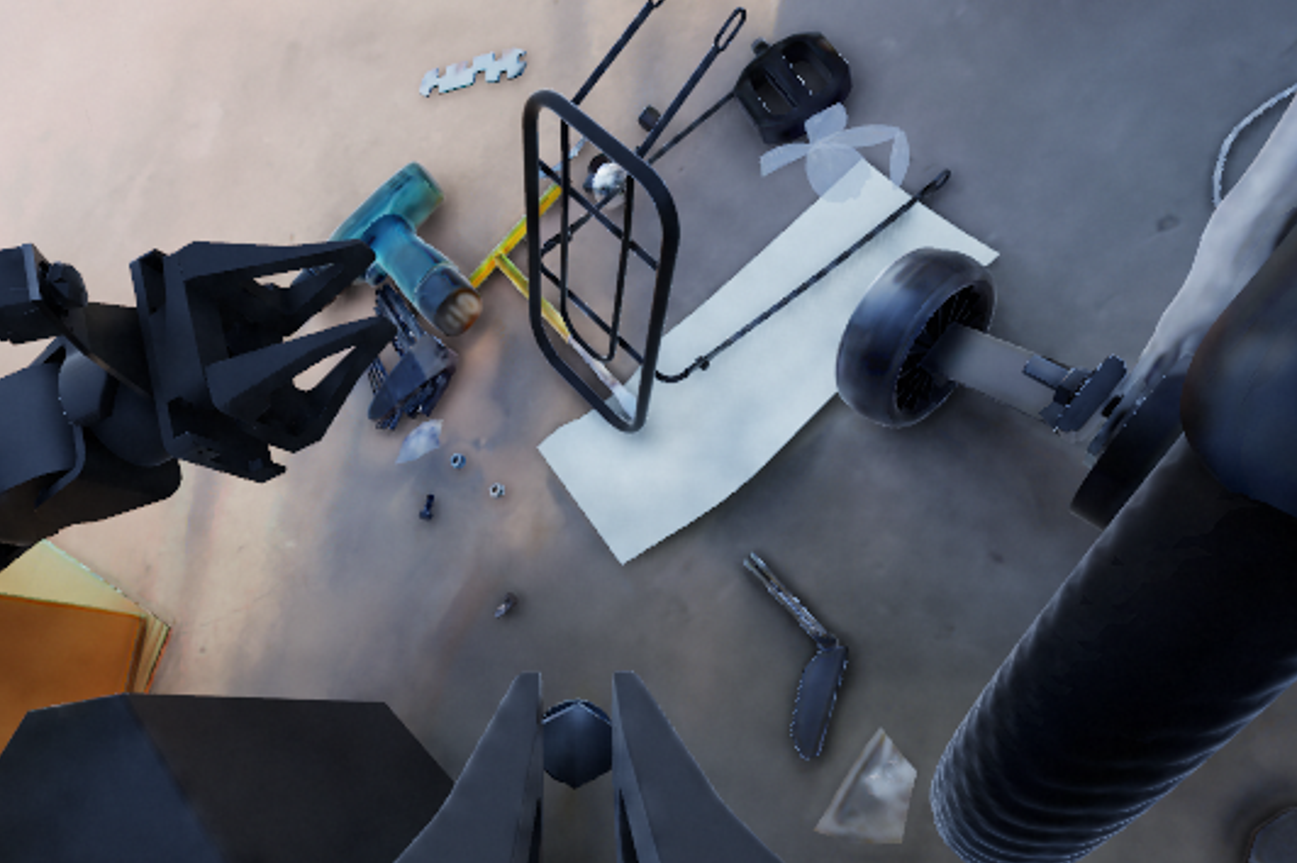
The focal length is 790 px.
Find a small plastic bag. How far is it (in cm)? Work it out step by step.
Position in the image: (886, 805)
Opposite edges: (853, 843), (904, 758)
Size in pixels = sqrt((904 - 853)**2 + (843 - 758)**2) = 99 px
Actual size ~ 5.9 cm
Distance = focal length * actual size / size in pixels = 790 * 5.9 / 99 = 47.1 cm
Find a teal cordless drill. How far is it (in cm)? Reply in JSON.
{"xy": [396, 208], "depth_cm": 73.5}
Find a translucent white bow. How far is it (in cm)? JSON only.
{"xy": [839, 159], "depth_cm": 55.5}
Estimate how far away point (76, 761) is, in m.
0.427
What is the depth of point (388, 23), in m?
0.872
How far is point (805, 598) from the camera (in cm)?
51.5
